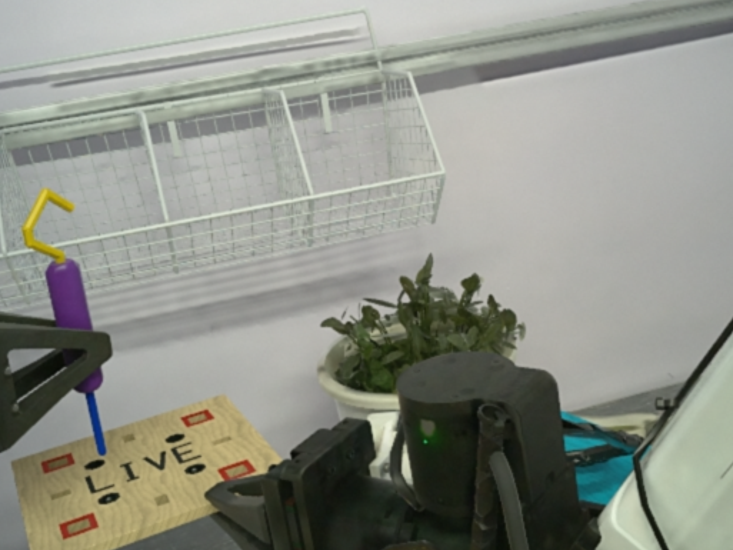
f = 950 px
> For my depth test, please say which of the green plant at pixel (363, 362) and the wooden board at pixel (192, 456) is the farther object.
The green plant
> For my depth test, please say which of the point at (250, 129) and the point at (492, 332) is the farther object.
The point at (250, 129)
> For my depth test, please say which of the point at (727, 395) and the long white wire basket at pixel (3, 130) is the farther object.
The long white wire basket at pixel (3, 130)
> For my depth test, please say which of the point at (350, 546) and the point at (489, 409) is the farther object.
The point at (350, 546)
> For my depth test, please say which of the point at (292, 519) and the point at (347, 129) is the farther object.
The point at (347, 129)
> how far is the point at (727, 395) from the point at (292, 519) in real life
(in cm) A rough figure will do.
24 centimeters
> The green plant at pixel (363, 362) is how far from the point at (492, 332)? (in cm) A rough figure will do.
11 centimeters
